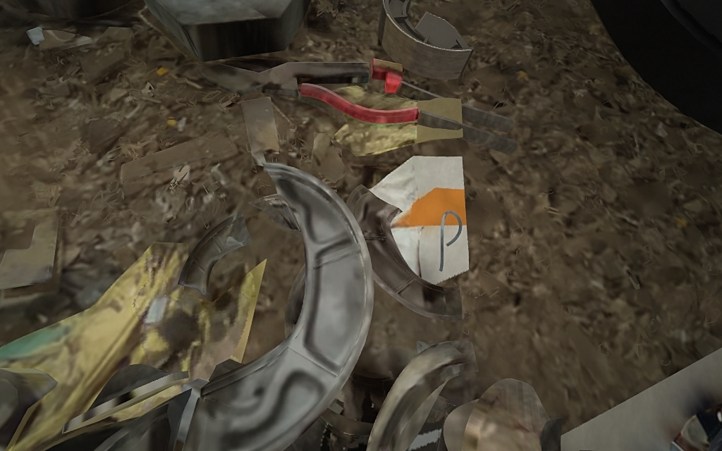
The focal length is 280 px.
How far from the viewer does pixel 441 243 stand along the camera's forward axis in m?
0.224

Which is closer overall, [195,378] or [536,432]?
[536,432]

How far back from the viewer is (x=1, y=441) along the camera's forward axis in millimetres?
178

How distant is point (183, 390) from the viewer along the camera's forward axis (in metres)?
0.144

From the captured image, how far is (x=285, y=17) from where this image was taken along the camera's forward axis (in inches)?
11.37

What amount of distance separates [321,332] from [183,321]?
147mm

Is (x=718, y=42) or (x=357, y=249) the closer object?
(x=357, y=249)

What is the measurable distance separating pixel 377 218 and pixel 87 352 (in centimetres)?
23.9

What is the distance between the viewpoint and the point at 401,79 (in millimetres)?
280

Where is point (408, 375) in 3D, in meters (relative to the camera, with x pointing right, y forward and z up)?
(0.033, 0.195, -0.103)

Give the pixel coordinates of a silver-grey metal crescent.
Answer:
[335, 328]

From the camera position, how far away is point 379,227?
23.0cm

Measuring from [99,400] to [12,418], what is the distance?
0.049 metres

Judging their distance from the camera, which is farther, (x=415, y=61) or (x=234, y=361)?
(x=415, y=61)

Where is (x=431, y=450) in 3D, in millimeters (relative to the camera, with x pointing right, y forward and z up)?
(46, 183, -145)

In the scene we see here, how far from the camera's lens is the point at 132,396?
0.570 feet

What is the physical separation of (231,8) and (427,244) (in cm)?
29.5

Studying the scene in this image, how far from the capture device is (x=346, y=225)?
157mm
